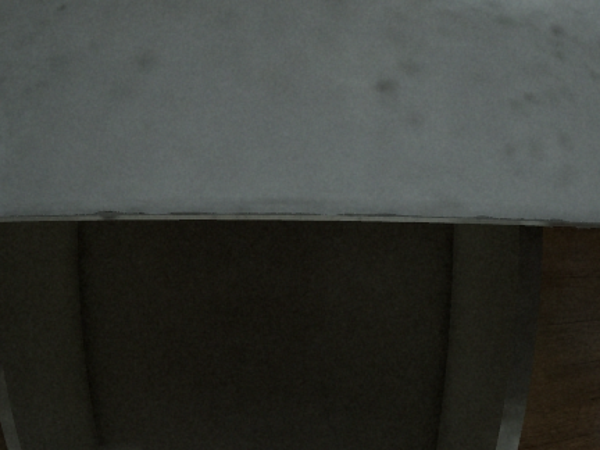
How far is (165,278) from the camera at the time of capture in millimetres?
232

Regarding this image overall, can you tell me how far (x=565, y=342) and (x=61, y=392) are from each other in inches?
48.10

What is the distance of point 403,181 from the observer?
7.3 cm

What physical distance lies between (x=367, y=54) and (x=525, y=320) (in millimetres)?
129

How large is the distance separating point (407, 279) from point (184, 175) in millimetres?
179

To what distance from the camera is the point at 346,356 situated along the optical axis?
8.93 inches

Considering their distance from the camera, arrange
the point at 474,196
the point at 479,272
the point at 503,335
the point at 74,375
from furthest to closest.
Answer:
1. the point at 74,375
2. the point at 479,272
3. the point at 503,335
4. the point at 474,196

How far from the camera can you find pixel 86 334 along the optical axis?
23.4cm

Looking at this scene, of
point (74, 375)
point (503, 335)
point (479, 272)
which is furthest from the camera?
point (74, 375)

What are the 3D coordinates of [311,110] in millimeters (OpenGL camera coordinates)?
(2, 22, -73)

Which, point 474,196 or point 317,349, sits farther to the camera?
point 317,349

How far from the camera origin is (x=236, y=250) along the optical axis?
0.230 m

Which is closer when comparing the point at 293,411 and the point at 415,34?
the point at 415,34

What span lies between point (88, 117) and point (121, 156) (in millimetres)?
13

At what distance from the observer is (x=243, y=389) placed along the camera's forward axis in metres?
0.229

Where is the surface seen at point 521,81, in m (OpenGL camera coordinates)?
(0.047, 0.031, -0.072)

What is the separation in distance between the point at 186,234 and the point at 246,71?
17.2cm

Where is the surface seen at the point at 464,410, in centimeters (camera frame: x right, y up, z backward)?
(8.9, -10.1, -18.6)

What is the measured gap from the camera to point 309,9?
0.242ft

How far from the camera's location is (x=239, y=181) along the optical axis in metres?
0.074

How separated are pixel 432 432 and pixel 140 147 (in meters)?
0.243

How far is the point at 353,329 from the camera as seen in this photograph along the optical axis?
0.744ft

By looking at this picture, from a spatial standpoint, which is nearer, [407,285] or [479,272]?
[479,272]
